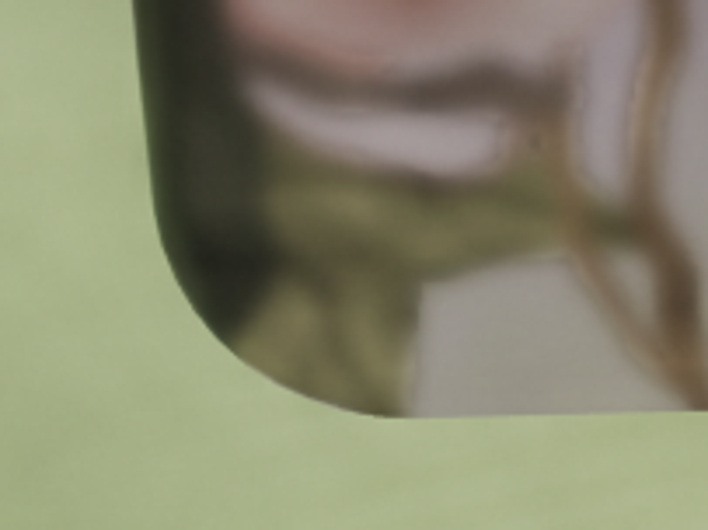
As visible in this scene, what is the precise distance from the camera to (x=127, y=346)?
0.22 meters

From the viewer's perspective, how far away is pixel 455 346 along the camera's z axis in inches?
4.67

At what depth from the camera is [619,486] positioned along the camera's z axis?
0.22 m

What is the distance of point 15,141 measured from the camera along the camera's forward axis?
0.675ft

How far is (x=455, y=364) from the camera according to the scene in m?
0.12

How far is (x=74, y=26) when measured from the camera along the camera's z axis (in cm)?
20.0

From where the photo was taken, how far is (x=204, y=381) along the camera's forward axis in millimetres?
217

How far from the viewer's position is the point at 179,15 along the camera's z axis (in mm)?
110
